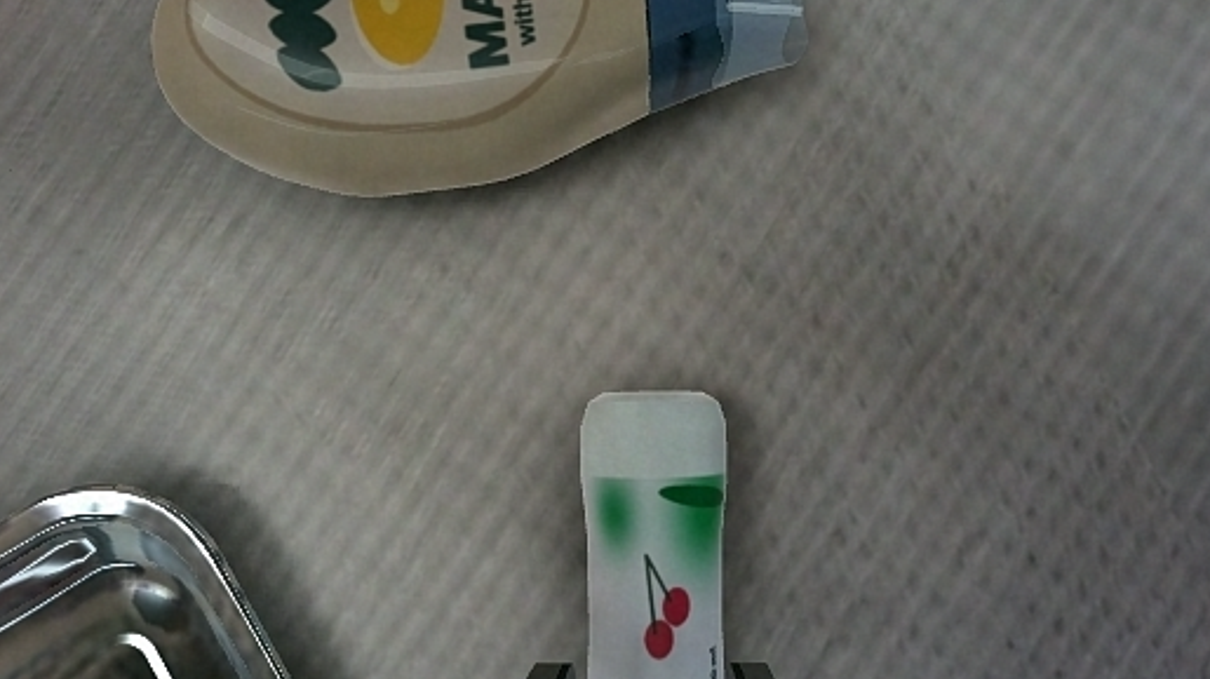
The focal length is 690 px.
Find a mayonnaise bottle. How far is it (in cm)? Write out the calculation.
Position in the image: (341, 12)
Opposite edges: (152, 49), (805, 49)
Apparent size = 805 − 152 = 653 px
True size ≈ 14.8 cm
Distance from the camera = focal length × true size / apparent size = 690 × 14.8 / 653 = 15.6 cm
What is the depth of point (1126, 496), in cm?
19.2
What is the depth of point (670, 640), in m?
0.15
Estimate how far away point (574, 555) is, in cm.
19.1
